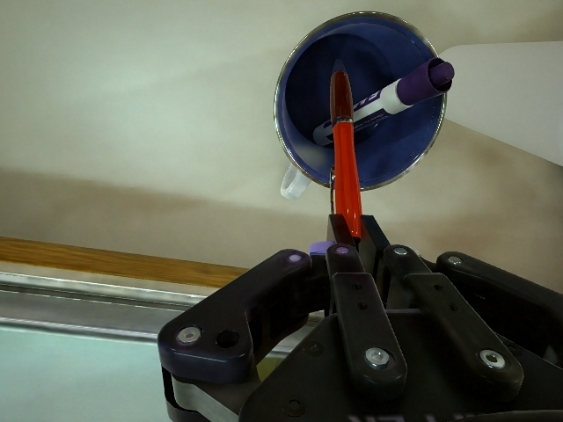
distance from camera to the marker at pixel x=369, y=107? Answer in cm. 20.6 centimetres
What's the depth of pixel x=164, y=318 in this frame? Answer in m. 0.213 metres
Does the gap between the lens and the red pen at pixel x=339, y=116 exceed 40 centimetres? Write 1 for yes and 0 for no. 0
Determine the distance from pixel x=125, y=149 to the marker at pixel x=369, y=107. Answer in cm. 20.1 centimetres
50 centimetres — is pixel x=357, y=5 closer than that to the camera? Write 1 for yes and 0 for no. 1
